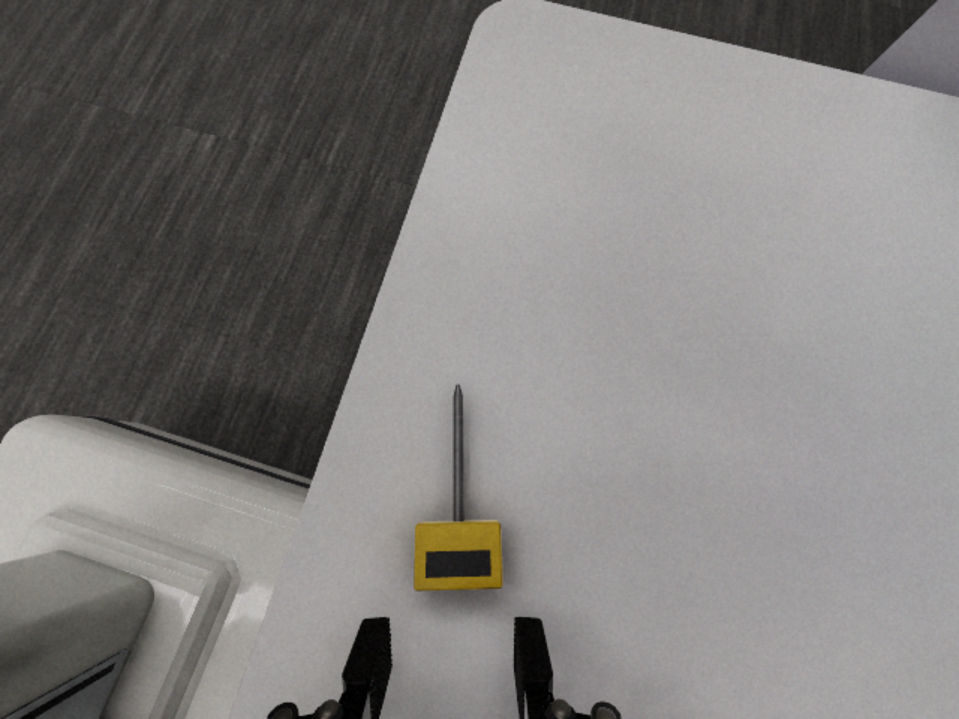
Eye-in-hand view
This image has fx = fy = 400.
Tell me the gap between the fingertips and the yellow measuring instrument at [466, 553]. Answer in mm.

28 mm.

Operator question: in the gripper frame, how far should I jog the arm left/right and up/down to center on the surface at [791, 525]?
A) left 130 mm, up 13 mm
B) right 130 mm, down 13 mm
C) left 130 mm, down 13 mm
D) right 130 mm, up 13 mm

D

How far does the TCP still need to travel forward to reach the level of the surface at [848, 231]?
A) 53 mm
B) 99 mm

B

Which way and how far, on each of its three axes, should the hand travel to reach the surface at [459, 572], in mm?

Right 1 mm, up 11 mm, forward 20 mm.

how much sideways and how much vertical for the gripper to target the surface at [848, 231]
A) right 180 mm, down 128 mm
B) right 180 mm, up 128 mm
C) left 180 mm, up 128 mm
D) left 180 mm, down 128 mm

B

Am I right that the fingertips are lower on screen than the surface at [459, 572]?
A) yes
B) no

A

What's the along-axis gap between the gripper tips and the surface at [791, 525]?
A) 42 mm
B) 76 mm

A

